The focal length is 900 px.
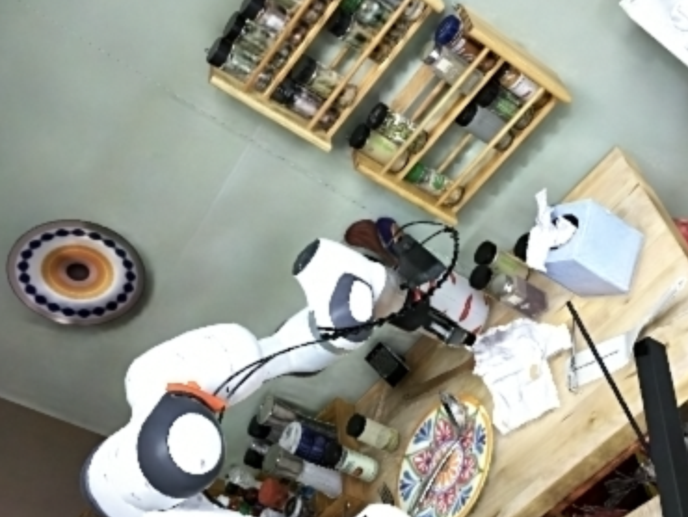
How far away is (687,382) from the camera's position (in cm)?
130.8

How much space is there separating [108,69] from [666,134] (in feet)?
3.373

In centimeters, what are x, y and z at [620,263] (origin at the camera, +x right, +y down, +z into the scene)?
(45.8, 0.8, 146.8)

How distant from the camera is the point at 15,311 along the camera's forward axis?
182.6 cm

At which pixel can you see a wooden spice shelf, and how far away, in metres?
(484, 36), 1.425 metres

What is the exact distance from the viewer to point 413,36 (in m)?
1.520

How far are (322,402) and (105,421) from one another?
485 mm

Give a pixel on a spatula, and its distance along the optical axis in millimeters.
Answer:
(605, 350), 1455 millimeters

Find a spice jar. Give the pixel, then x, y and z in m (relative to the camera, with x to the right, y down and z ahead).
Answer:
(502, 103), at (0.276, -0.269, 1.537)

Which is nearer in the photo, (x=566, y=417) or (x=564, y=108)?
(x=566, y=417)

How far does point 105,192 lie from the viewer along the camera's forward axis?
1668 millimetres

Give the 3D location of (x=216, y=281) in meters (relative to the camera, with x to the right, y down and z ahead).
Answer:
(-0.255, 0.046, 1.817)

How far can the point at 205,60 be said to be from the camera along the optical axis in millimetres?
1521

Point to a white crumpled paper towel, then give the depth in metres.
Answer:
(510, 393), 1.594 metres

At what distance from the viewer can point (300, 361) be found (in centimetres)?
138.3

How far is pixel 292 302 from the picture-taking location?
73.43 inches

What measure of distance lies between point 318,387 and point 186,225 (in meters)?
0.522

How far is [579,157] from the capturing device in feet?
5.567

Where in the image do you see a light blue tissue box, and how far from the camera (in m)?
[608,261], 1.456 m

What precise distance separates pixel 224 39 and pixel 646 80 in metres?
0.763

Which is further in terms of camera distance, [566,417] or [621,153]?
[621,153]

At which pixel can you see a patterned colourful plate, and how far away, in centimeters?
[465, 477], 160.4 centimeters

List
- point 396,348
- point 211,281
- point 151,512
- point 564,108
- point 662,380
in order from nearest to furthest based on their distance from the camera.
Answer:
point 662,380 < point 151,512 < point 564,108 < point 211,281 < point 396,348
